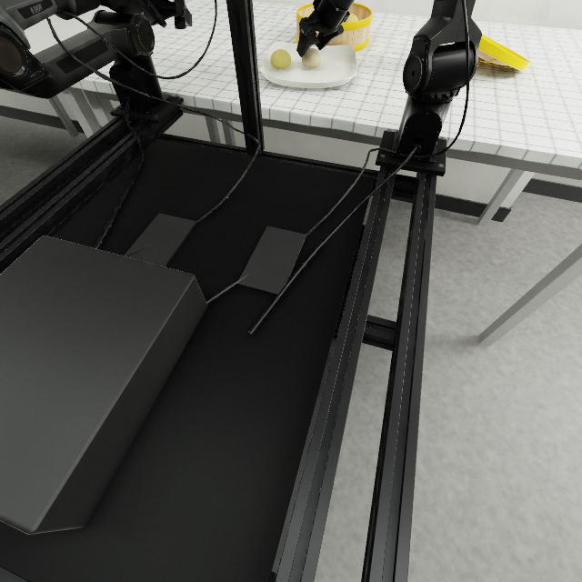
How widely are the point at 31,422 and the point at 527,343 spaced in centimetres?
144.6

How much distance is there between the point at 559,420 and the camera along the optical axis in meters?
0.999

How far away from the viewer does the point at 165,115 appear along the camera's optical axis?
2.216 ft

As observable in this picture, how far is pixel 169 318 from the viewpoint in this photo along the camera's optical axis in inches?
13.16

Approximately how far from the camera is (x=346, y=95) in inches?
27.69

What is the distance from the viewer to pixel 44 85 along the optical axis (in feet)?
1.524

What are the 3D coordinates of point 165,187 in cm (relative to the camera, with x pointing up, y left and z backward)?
(19.6, 23.7, -57.3)

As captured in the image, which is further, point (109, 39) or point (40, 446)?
point (109, 39)

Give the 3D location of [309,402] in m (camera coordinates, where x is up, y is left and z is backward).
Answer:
(-0.128, -0.021, -0.347)

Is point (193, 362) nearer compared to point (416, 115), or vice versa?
point (193, 362)

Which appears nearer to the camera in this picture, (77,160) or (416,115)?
(416,115)

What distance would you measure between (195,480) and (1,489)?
154 mm

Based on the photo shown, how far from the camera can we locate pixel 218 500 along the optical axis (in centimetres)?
29.5

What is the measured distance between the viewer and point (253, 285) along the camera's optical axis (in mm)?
435

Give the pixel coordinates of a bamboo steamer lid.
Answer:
(511, 59)

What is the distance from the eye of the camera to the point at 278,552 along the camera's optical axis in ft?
2.051

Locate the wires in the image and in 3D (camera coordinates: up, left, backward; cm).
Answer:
(297, 272), at (2.8, -1.0, -44.6)

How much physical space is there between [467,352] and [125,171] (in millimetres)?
1224

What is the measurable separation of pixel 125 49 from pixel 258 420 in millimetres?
699
